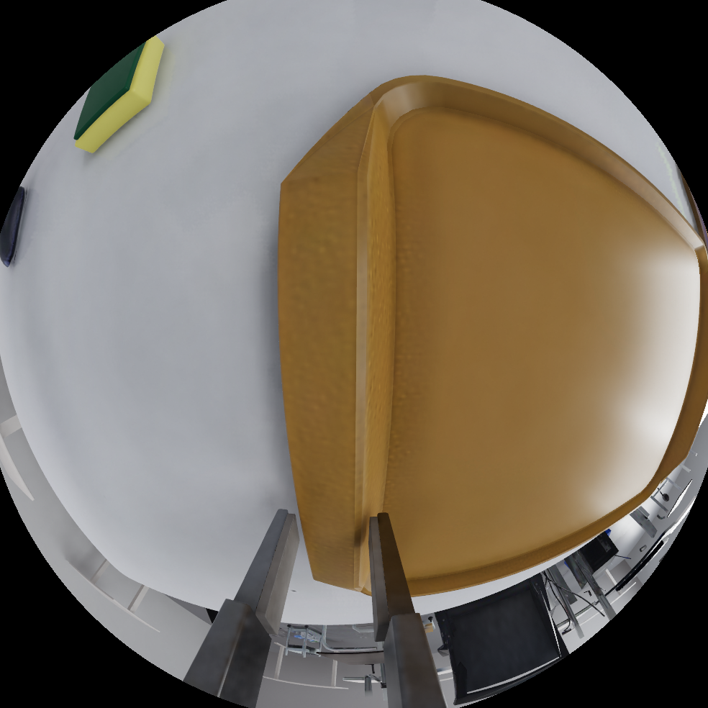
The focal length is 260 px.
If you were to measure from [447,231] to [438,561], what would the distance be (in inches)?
7.93

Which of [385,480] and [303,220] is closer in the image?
[303,220]

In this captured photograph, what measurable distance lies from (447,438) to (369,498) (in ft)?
0.147

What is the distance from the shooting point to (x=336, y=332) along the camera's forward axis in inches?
2.58

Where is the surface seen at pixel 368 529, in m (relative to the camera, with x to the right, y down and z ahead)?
(0.006, 0.078, 0.095)

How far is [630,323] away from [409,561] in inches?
8.43

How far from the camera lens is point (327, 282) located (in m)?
0.063

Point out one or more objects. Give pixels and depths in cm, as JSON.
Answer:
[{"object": "golden-brown tray", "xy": [520, 399], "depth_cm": 10.4}]

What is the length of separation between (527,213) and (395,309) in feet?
0.254

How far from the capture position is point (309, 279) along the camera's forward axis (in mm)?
64

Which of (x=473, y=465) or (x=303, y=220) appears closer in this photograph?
(x=303, y=220)

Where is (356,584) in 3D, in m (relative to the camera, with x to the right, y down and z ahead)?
(0.001, 0.118, 0.094)

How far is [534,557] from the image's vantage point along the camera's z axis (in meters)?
0.132

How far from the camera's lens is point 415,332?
3.83 inches

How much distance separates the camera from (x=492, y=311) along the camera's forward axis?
9.5 centimetres

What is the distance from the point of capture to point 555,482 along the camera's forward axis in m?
0.118

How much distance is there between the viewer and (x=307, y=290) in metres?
0.065
